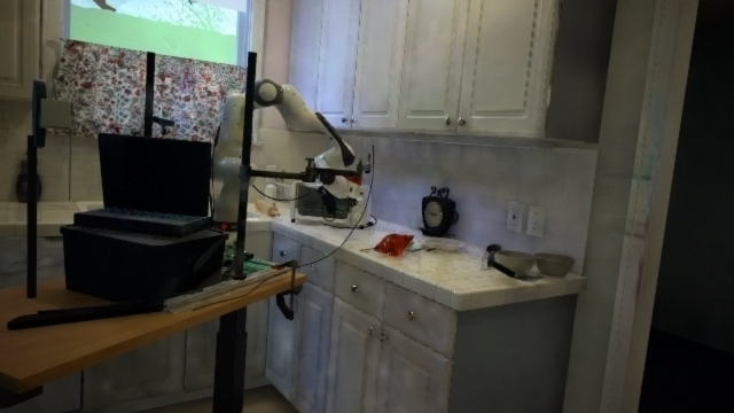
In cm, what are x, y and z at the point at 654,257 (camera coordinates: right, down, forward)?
(95.1, 16.9, 174.0)

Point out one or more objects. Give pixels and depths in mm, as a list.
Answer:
- cabinet door (380,106): 2405 mm
- laptop (171,168): 1760 mm
- drawer (362,297): 1959 mm

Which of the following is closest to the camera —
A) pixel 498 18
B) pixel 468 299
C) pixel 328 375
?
pixel 468 299

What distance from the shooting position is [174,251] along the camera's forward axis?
60.32 inches

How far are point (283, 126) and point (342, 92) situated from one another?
694 millimetres

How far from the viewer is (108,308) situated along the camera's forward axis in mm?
1462

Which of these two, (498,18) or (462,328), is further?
(498,18)

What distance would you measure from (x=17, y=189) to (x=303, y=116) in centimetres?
147.9

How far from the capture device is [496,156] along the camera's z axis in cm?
223.1

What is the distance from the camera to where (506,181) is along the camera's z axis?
7.166 ft

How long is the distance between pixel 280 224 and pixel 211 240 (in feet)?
2.835

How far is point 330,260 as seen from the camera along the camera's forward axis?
7.063 ft

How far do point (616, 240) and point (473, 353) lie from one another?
643mm

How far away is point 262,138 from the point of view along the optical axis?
3.169 meters

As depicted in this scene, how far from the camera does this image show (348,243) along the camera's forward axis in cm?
215.2

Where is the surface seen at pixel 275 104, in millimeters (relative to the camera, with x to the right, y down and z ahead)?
(-360, -401, 2074)

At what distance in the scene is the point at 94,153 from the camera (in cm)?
268.3

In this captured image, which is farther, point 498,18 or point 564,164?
point 564,164
